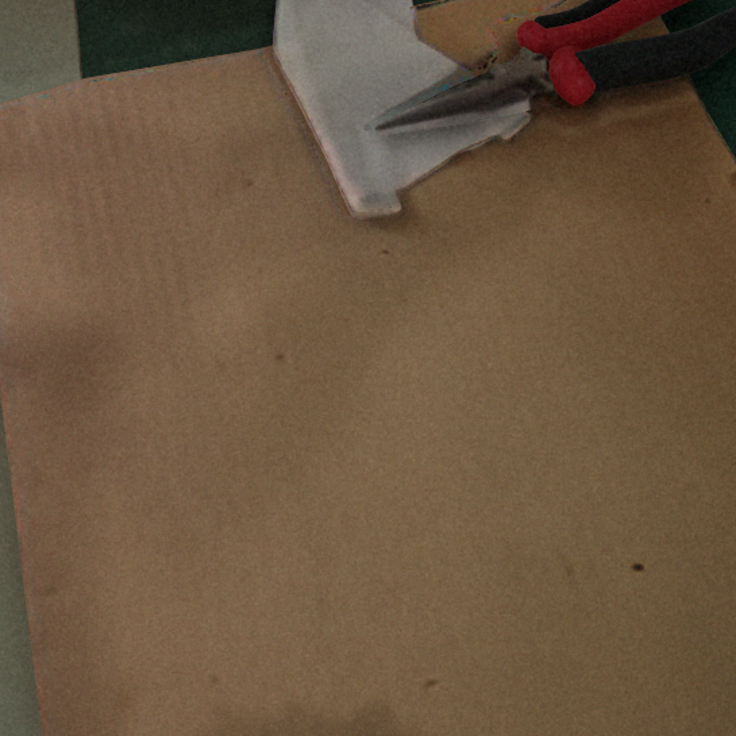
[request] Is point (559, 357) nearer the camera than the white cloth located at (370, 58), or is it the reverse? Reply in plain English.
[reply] Of the white cloth located at (370, 58) and point (559, 357), the one nearer the lens is point (559, 357).
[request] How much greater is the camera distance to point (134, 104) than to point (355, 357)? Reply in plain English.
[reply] With point (355, 357) set to zero depth, point (134, 104) sits at 0.054 m.
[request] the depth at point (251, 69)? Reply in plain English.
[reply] The z-distance from the camera to point (251, 69) is 0.384 m.
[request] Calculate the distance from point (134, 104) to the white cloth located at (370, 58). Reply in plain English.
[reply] The distance separating point (134, 104) and the white cloth located at (370, 58) is roughly 0.095 m.
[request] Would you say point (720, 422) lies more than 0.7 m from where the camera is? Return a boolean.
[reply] False
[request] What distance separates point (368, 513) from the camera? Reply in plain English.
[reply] The photo places point (368, 513) at a depth of 0.294 m.
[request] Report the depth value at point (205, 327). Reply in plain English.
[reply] The distance from the camera to point (205, 327) is 0.326 m.
